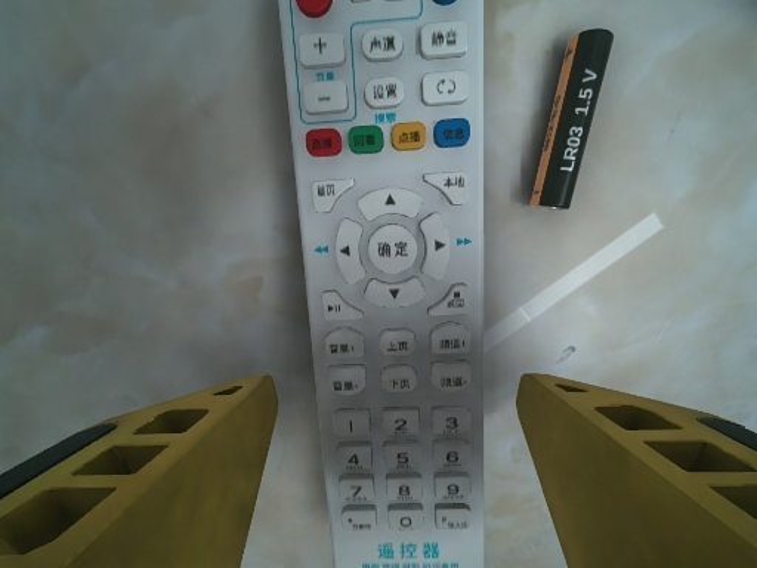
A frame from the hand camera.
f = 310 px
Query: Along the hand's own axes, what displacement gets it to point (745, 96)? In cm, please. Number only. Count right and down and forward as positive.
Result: 9.7, -7.7, 3.4
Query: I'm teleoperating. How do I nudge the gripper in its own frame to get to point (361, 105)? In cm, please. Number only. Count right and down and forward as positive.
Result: -1.0, -7.4, 1.8
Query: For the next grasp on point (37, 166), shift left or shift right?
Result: left
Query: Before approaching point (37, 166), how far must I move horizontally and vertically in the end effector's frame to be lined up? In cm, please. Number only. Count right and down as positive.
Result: -11.3, -5.8
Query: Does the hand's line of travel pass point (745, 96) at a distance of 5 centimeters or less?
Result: no
